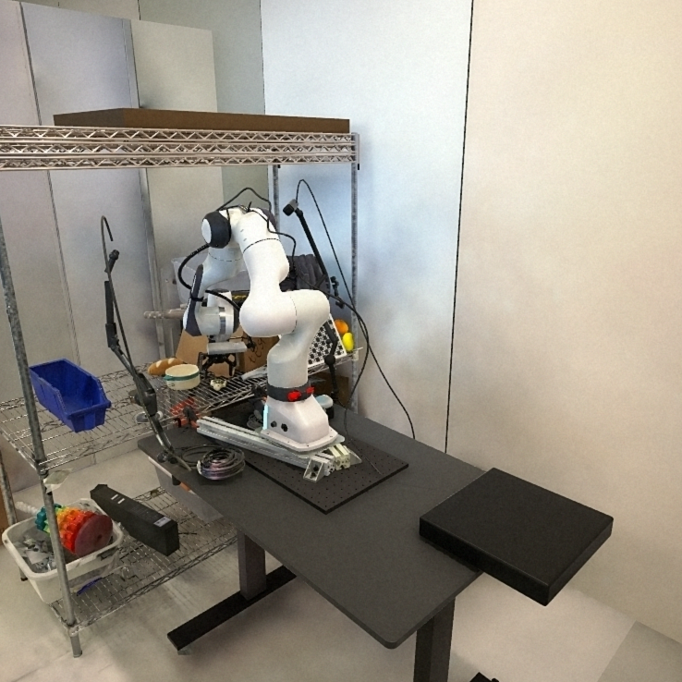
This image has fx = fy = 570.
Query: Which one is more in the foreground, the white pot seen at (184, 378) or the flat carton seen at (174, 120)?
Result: The flat carton.
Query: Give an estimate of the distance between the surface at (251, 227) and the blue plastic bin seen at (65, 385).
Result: 1.03 m.
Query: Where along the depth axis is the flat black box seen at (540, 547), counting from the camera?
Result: 1.13 m.
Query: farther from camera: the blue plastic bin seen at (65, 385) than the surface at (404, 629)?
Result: Yes.
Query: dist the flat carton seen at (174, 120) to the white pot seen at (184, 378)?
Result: 0.89 m.
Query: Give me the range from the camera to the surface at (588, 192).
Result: 1.75 m.
